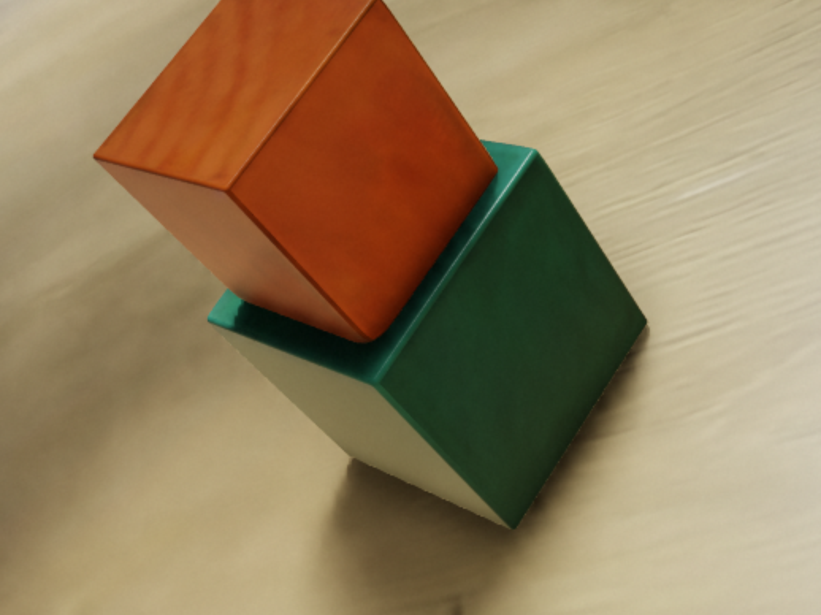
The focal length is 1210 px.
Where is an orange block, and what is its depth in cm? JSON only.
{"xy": [294, 217], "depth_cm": 17.7}
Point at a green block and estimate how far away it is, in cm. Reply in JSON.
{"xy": [482, 419], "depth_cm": 21.1}
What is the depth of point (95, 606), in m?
0.273
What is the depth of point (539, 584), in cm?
21.7
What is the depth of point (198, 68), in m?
0.192
